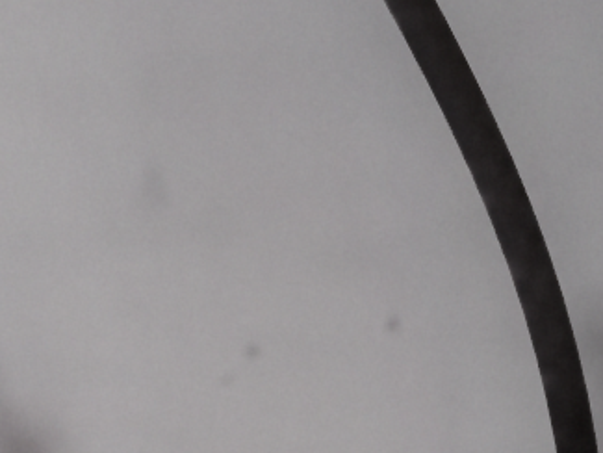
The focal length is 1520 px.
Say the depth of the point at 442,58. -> Roughly 9.5 centimetres from the viewpoint.
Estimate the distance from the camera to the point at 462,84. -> The camera is 9.5 centimetres from the point at 462,84.
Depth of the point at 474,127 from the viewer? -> Estimated at 9.6 centimetres.
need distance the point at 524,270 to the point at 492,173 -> 0.7 centimetres or so.
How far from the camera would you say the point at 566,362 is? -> About 10.0 centimetres.
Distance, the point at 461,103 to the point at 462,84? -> I'd say 0.1 centimetres.
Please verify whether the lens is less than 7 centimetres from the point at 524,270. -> no
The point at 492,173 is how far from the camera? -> Somewhere near 9.7 centimetres.
